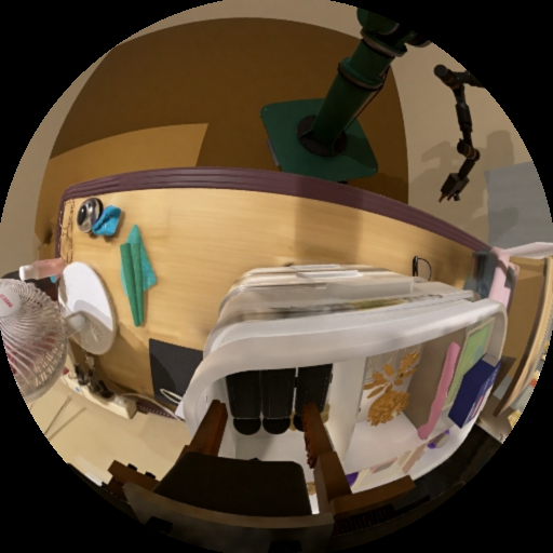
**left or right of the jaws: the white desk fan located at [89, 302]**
left

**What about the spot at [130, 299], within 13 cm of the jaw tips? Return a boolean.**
false

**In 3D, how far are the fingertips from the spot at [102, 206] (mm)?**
around 423 mm

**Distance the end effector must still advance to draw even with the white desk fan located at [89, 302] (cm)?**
around 17.5 cm

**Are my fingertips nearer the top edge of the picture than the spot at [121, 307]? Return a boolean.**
false

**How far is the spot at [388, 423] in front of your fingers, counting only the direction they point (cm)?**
around 1.8 cm

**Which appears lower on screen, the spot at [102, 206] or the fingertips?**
the fingertips

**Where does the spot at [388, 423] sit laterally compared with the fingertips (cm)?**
right 10.4 cm

